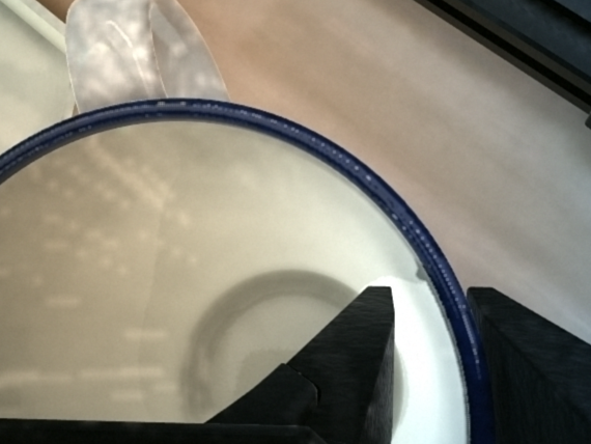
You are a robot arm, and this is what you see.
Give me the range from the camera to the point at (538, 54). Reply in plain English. Along the camera's viewing axis, the point at (538, 54) is 189 millimetres out.
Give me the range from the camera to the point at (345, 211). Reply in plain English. Along the camera's viewing axis, the point at (345, 211) is 108 millimetres out.
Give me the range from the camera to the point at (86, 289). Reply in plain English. Along the camera's viewing axis, the point at (86, 289) is 138 millimetres out.
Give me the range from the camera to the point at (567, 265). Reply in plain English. Along the camera's viewing axis, the point at (567, 265) is 194 millimetres out.
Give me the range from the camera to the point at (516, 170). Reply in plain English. Along the camera's viewing axis, the point at (516, 170) is 202 millimetres out.
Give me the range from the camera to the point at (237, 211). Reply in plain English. Along the camera's viewing axis, the point at (237, 211) is 138 millimetres out.
